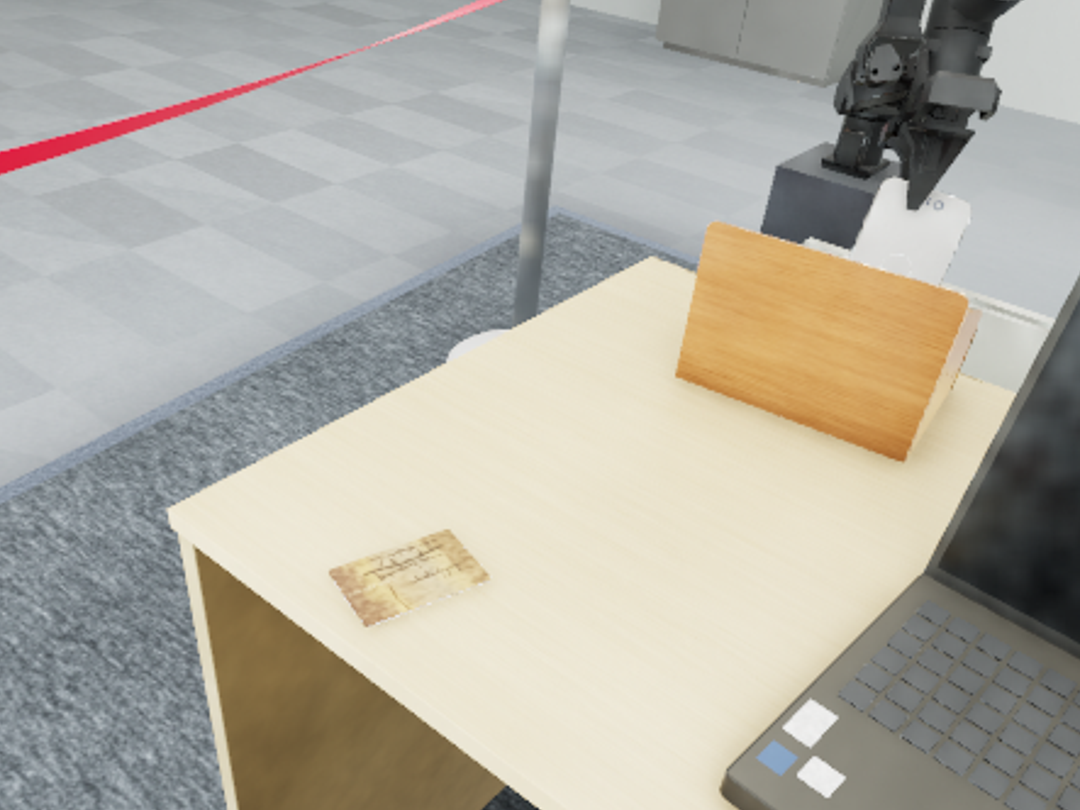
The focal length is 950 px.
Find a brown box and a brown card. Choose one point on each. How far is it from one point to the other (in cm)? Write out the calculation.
Brown box: pixel (864, 347), depth ≈ 68.1 cm
Brown card: pixel (398, 579), depth ≈ 57.4 cm
Gap in the image plane ≈ 36.0 cm
Depth gap = 68.1 − 57.4 = 10.7 cm
Distance = √(gap in the image plane² + depth gap²) = √(36.0² + 10.7²) = 37.6 cm
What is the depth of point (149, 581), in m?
1.571
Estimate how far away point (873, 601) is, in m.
0.586
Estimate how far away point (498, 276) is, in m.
2.556
